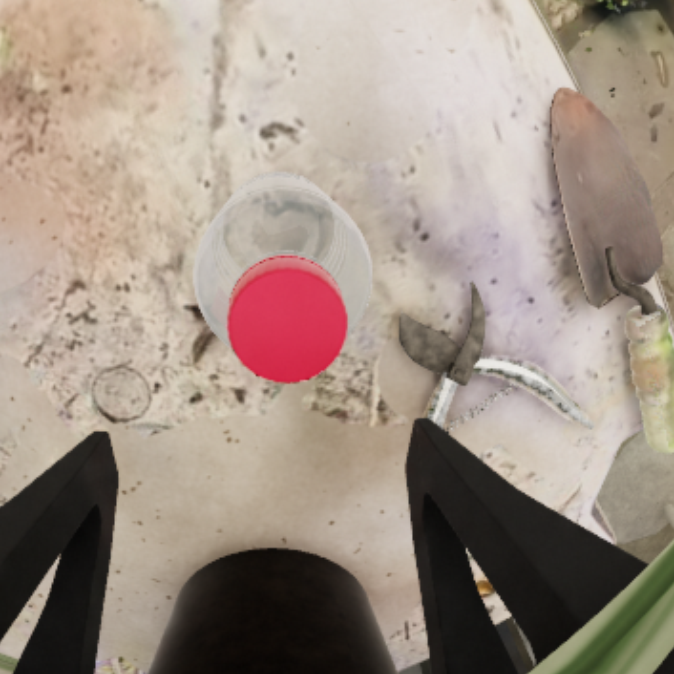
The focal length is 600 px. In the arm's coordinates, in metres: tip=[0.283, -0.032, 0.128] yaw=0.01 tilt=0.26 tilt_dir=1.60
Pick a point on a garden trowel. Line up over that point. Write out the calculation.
Garden trowel: at (611, 252)
Going straight down, the gripper lands at: (262, 375)
Gap right in the image ~ 0.219 m
Gap up in the image ~ 0.003 m
Image right, in the arm's axes = (cos(yaw), sin(yaw)) = (cos(0.01), sin(0.01)) = (1.000, 0.010)
Image up, in the arm's axes = (-sin(yaw), cos(yaw)) = (-0.010, 1.000)
Move = gap right * image right + gap up * image up = 0.219 * (1.000, 0.010) + 0.003 * (-0.010, 1.000) = (0.219, 0.005) m
Target = tip + move = (0.283, -0.032) + (0.219, 0.005) = (0.502, -0.027) m
Length of the move = sqrt(0.219**2 + 0.005**2) = 0.219 m
Lined up to begin with (within 0.02 m)? 0.219 >= 0.02, so no
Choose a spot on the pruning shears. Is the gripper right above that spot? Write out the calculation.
Pruning shears: at (417, 348)
Going straight down, the gripper lands at: (262, 375)
Gap right in the image ~ 0.091 m
Gap up in the image ~ -0.060 m, ignoring height (the point only appears above the landing spot because of the viewpoint)
Image right, in the arm's axes = (cos(yaw), sin(yaw)) = (cos(0.01), sin(0.01)) = (1.000, 0.010)
Image up, in the arm's axes = (-sin(yaw), cos(yaw)) = (-0.010, 1.000)
Move = gap right * image right + gap up * image up = 0.091 * (1.000, 0.010) + (-0.060) * (-0.010, 1.000) = (0.092, -0.059) m
Target = tip + move = (0.283, -0.032) + (0.092, -0.059) = (0.375, -0.091) m
Length of the move = sqrt(0.092**2 + (-0.059)**2) = 0.109 m
Lined up (within 0.02 m)? 0.109 >= 0.02, so no
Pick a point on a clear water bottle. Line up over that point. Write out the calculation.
Clear water bottle: at (241, 241)
Going straight down, the gripper lands at: (262, 375)
Gap right in the image ~ -0.007 m
Gap up in the image ~ 0.029 m
Image right, in the arm's axes = (cos(yaw), sin(yaw)) = (cos(0.01), sin(0.01)) = (1.000, 0.010)
Image up, in the arm's axes = (-sin(yaw), cos(yaw)) = (-0.010, 1.000)
Move = gap right * image right + gap up * image up = -0.007 * (1.000, 0.010) + 0.029 * (-0.010, 1.000) = (-0.007, 0.029) m
Target = tip + move = (0.283, -0.032) + (-0.007, 0.029) = (0.276, -0.003) m
Length of the move = sqrt((-0.007)**2 + 0.029**2) = 0.030 m
Lined up to begin with (within 0.02 m)? 0.030 >= 0.02, so no
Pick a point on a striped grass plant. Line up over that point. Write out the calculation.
Striped grass plant: at (277, 667)
Going straight down, the gripper lands at: (262, 375)
Gap right in the image ~ 0.007 m
Gap up in the image ~ -0.195 m
Image right, in the arm's axes = (cos(yaw), sin(yaw)) = (cos(0.01), sin(0.01)) = (1.000, 0.010)
Image up, in the arm's axes = (-sin(yaw), cos(yaw)) = (-0.010, 1.000)
Move = gap right * image right + gap up * image up = 0.007 * (1.000, 0.010) + (-0.195) * (-0.010, 1.000) = (0.009, -0.195) m
Target = tip + move = (0.283, -0.032) + (0.009, -0.195) = (0.292, -0.227) m
Length of the move = sqrt(0.009**2 + (-0.195)**2) = 0.195 m
Lined up to begin with (within 0.02 m)? 0.195 >= 0.02, so no
